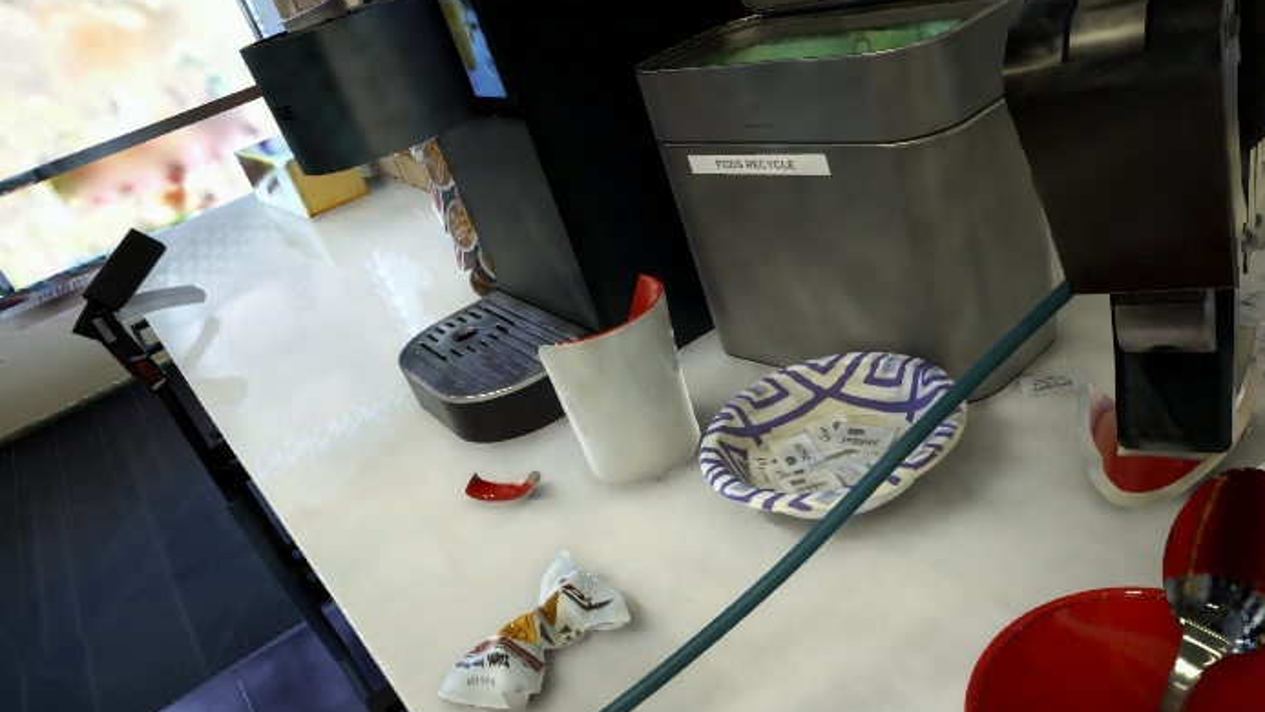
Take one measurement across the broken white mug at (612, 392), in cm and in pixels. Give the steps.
True span ≈ 7.7 cm
Opposite edges: (566, 414), (678, 362)
Span in the image = √((678 - 566)² + (414 - 362)²) = 123 px
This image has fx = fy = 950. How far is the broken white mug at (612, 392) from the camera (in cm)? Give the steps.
Depth = focal length · true span / span in the image = 950 · 7.7 / 123 = 59.5 cm
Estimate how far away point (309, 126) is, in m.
0.651
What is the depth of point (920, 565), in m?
0.472
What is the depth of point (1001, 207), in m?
0.533
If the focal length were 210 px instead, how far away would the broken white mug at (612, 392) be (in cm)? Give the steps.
Depth = focal length · true span / span in the image = 210 · 7.7 / 123 = 13.1 cm
